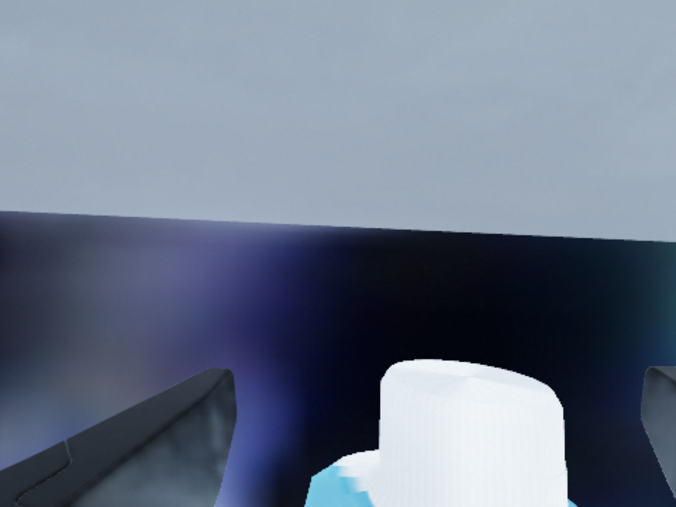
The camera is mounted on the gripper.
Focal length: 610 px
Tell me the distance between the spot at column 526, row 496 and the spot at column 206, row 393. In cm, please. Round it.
It's about 5 cm.
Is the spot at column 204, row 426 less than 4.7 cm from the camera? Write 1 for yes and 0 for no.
0
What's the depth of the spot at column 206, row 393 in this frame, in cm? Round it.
About 9 cm from the camera.
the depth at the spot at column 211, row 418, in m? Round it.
It's about 0.10 m away.
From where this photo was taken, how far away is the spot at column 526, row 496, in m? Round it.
Estimated at 0.09 m.
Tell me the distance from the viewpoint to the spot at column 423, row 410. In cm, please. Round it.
Around 10 cm.
